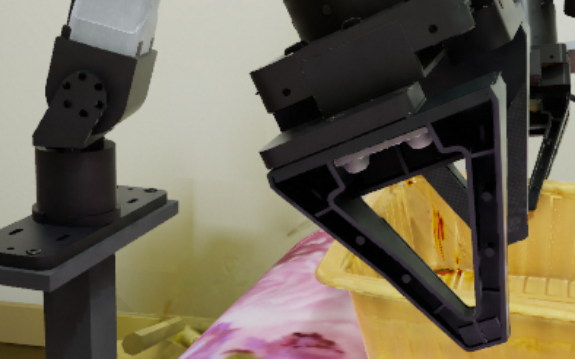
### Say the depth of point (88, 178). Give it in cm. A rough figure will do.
68

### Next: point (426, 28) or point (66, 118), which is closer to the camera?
point (426, 28)

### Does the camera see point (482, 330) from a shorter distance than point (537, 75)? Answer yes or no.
Yes.

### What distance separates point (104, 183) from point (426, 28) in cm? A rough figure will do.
50

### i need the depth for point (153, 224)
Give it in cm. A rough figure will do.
76

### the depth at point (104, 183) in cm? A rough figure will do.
70

